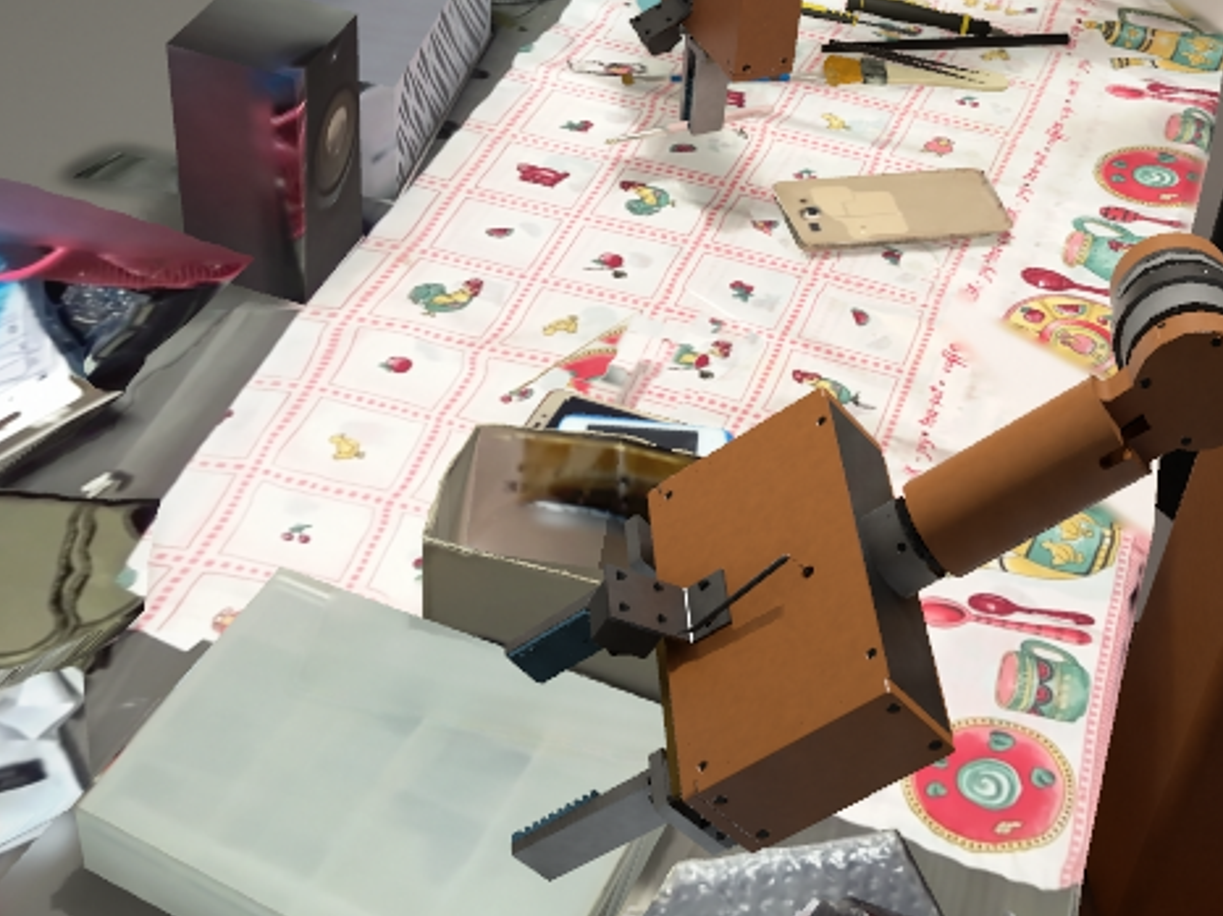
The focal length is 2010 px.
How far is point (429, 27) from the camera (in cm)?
137.9
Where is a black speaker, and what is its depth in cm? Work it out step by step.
Position in the image: (274, 98)
Edge pixels: (176, 146), (359, 142)
Size in the image = √((359 − 176)² + (146 − 142)²) = 183 px
Actual size ≈ 11.7 cm
Depth = focal length × actual size / size in the image = 2010 × 11.7 / 183 = 128.5 cm
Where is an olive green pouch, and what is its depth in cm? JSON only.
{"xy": [77, 562], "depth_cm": 109.2}
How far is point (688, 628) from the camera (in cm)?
73.9
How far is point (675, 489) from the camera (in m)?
0.81
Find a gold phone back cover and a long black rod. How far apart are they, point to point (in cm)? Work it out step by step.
Gold phone back cover: pixel (914, 219), depth ≈ 139.7 cm
Long black rod: pixel (1064, 38), depth ≈ 159.8 cm
Difference in the image plane ≈ 22.1 cm
Depth difference = 159.8 − 139.7 = 20.1 cm
Total distance = √(difference in the image plane² + depth difference²) = √(22.1² + 20.1²) = 29.9 cm
